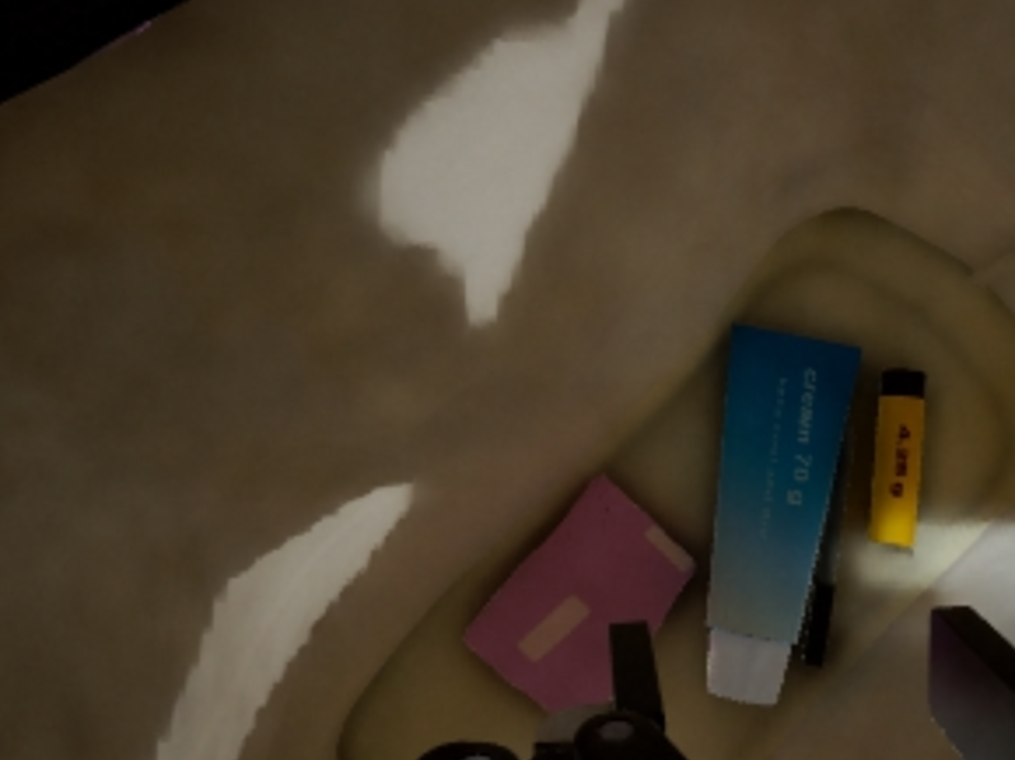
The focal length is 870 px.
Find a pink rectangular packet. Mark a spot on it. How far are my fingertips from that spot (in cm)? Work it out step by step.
Where the fingertips would meet: at (784, 656), depth ≈ 16.4 cm
Pink rectangular packet: at (554, 614), depth ≈ 31.9 cm
Ahead = object depth − fingertip depth = 31.9 − 16.4 = 15.5 cm
Right of the fingertips ≈ -5.2 cm
Down from the fingertips ≈ 2.6 cm
Straight-line distance = √(ahead² + right² + down²) = √(15.5² + (-5.2)² + 2.6²) = 16.6 cm
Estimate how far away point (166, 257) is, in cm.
12.8
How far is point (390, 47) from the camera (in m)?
0.130
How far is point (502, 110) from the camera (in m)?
0.159
